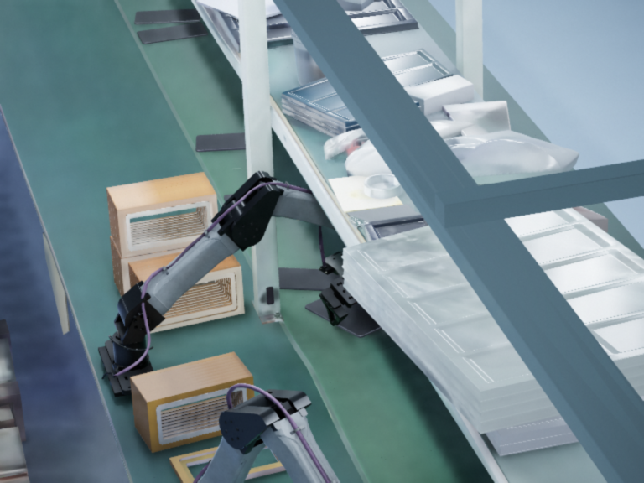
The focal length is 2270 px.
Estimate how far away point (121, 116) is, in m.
5.416
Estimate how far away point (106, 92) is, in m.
5.545
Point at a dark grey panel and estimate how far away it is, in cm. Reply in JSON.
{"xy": [167, 14], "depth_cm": 597.9}
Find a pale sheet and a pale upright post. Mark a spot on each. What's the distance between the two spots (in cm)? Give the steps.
Pale sheet: pixel (350, 189), depth ≈ 394.8 cm
Pale upright post: pixel (251, 50), depth ≈ 425.8 cm
Difference in the image plane ≈ 32.2 cm
Depth difference = 425.8 - 394.8 = 31.0 cm
Distance = √(difference in the image plane² + depth difference²) = √(32.2² + 31.0²) = 44.7 cm
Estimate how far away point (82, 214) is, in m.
4.958
